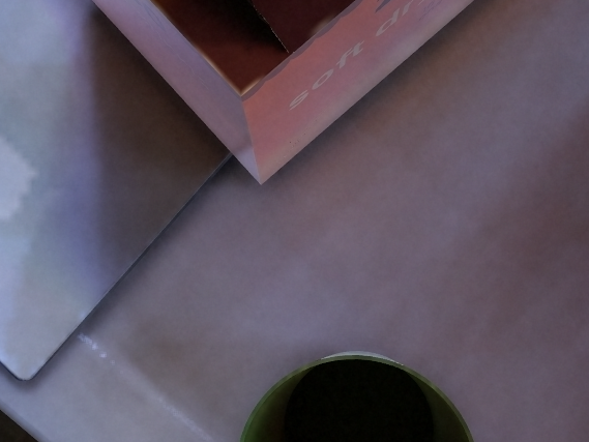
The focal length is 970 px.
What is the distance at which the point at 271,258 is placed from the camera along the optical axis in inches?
15.16

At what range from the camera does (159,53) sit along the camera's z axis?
0.33 m

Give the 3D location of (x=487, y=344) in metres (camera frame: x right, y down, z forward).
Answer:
(0.073, 0.047, 0.377)

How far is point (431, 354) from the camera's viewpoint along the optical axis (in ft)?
1.24

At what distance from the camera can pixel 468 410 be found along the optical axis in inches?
14.81

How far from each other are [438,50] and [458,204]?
0.06 meters

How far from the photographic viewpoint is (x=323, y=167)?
0.39m

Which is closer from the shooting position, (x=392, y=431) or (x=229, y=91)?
(x=229, y=91)

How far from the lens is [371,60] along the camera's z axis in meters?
0.33

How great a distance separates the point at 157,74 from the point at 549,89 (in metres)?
0.15

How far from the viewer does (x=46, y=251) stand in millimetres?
384

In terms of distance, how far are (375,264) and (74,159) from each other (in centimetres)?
12.7

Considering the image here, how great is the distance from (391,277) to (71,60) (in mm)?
155

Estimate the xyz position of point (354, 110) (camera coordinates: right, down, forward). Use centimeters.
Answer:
(2.3, -4.3, 38.6)

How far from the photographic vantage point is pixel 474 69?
38.4 centimetres

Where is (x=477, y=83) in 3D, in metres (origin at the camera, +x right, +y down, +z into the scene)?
(0.070, -0.053, 0.384)

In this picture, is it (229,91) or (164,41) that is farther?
(164,41)

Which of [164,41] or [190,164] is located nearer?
[164,41]

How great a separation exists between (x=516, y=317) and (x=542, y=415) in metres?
0.04

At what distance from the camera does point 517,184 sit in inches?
14.98

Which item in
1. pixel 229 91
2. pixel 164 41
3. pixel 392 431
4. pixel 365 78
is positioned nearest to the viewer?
pixel 229 91

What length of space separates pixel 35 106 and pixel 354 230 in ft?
0.45

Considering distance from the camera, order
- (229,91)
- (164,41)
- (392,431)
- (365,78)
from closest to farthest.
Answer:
(229,91)
(164,41)
(365,78)
(392,431)
